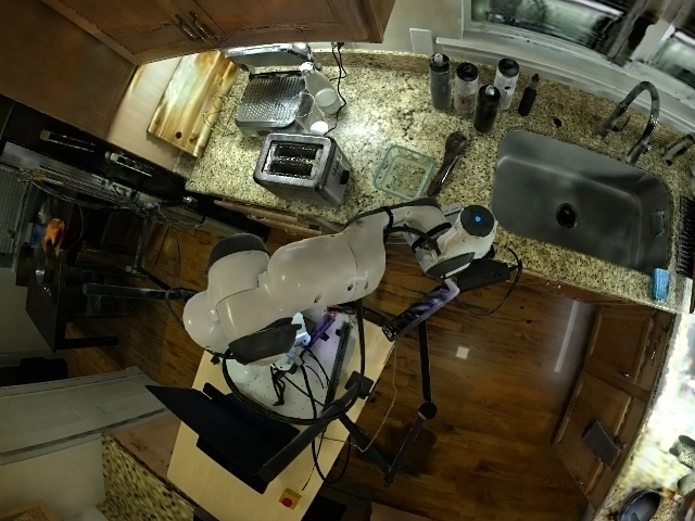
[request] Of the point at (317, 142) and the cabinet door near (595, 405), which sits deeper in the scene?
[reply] the cabinet door near (595, 405)
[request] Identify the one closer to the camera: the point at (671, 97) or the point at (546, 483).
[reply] the point at (671, 97)
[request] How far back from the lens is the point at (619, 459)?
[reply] 79.2 centimeters
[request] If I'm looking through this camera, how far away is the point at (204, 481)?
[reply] 115.7 centimeters
